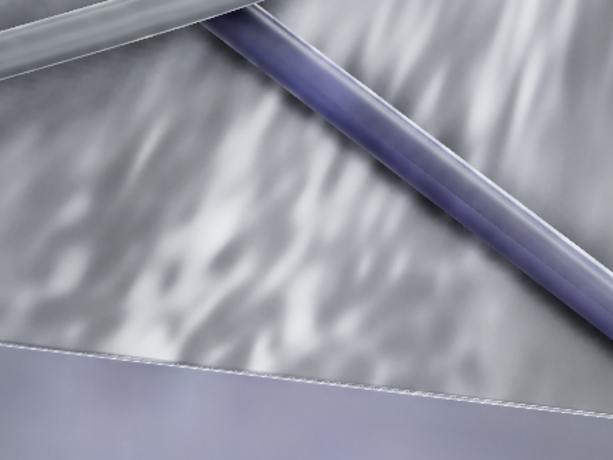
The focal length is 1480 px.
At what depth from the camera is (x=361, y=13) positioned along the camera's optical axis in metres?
0.262

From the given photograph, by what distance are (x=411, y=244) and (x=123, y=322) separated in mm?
50

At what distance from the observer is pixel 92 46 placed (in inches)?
9.72

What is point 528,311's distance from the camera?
24.5 cm

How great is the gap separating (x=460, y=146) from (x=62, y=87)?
7.1 centimetres

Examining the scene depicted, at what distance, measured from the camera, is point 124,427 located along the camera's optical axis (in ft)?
0.799

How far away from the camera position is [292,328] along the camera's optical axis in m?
0.247

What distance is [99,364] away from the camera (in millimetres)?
247

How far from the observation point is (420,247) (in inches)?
9.81

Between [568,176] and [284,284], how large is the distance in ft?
0.169

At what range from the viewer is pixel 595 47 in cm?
25.7

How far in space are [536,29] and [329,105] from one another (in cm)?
4.0

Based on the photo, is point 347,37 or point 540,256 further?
point 347,37

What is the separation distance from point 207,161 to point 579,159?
6.4cm

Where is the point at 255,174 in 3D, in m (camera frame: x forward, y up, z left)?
(0.255, 0.010, 0.009)

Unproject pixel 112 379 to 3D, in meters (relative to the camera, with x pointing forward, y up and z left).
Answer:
(0.246, -0.025, 0.032)

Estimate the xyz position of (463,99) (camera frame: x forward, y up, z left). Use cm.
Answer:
(25.6, 2.3, -2.7)

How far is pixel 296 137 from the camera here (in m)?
0.256
